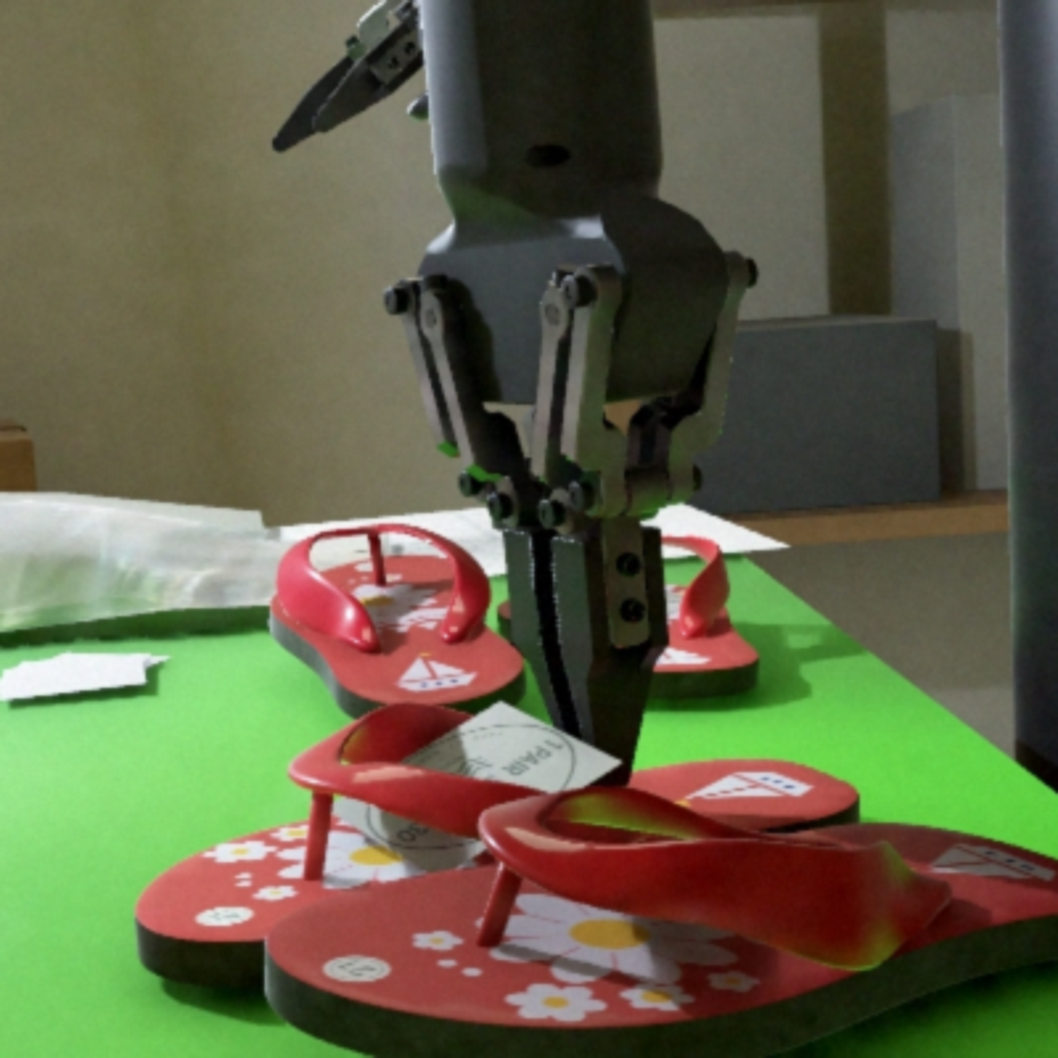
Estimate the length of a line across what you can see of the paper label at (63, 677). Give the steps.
Real span: about 5.0 cm
Edges: (0, 685), (142, 668)
Span in the image = sqrt((142 - 0)^2 + (685 - 668)^2) = 143 px
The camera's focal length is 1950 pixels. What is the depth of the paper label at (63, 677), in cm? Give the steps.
Distance = focal length * real span / span in the image = 1950 * 5.0 / 143 = 68.2 cm
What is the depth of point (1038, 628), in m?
0.601
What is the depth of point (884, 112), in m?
2.148
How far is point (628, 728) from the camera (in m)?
0.430
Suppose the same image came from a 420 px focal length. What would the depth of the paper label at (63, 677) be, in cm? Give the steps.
Distance = focal length * real span / span in the image = 420 * 5.0 / 143 = 14.7 cm
